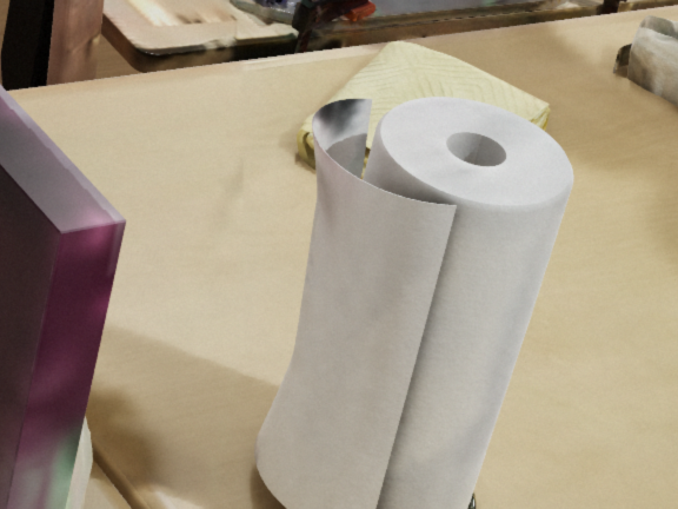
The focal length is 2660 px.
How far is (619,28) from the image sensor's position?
8.564ft

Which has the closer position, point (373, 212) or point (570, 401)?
point (373, 212)

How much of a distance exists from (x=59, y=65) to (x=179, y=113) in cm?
21.8

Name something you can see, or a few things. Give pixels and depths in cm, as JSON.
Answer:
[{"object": "white paper towel roll", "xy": [392, 314], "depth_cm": 174.7}]

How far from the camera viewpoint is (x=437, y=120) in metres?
1.78

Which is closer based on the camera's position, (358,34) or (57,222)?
(57,222)

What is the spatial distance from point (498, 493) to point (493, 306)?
0.23 metres

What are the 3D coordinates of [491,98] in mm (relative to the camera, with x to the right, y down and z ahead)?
(135, -139, 2362)

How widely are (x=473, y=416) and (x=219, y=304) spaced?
320 mm

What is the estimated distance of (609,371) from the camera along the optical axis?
2107 millimetres

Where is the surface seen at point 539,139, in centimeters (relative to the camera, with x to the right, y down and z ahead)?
(13.5, -7.7, 179.4)

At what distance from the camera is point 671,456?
2.03 metres

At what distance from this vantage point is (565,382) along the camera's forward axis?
6.828 ft

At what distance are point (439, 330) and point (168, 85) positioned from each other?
2.099ft

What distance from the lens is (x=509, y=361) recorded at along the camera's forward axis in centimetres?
180.7

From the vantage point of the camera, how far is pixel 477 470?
6.133 ft

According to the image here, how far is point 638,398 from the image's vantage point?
82.08 inches

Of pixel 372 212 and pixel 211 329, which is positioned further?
pixel 211 329
